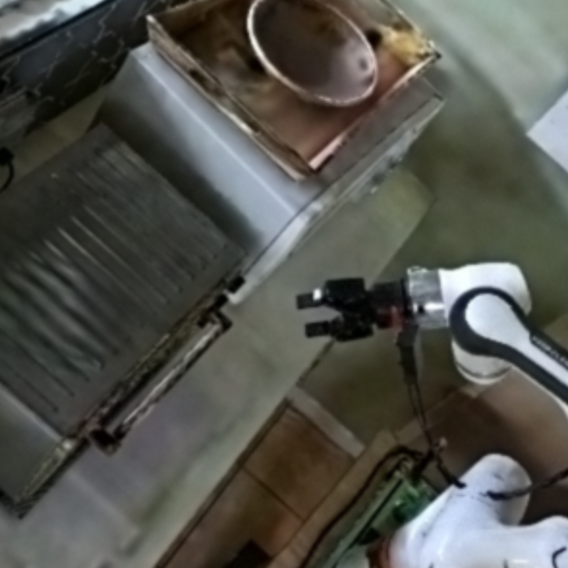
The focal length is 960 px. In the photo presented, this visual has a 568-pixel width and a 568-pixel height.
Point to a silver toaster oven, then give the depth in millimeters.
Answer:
[111, 267], 1380 millimeters

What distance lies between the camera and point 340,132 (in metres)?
1.650

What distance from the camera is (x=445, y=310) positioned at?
141.0cm

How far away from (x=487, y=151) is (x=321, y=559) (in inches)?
34.97

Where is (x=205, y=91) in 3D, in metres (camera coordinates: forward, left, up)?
(1.524, 0.124, 0.307)

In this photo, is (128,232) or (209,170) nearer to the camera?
(128,232)

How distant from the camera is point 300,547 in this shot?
5.822 ft

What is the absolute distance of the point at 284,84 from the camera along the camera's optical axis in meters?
1.564

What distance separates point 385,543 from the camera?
1609mm

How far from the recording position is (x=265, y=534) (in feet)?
8.624

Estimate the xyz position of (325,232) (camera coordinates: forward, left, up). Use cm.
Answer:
(195.1, -8.6, 10.5)

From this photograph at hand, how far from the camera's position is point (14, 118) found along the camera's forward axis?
4.881ft

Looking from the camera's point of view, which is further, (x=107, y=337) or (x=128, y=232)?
(x=128, y=232)

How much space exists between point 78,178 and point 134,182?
84mm

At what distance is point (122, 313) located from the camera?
135.3cm

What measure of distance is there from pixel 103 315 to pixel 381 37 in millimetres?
834

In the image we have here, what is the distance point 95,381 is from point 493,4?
41.96 inches
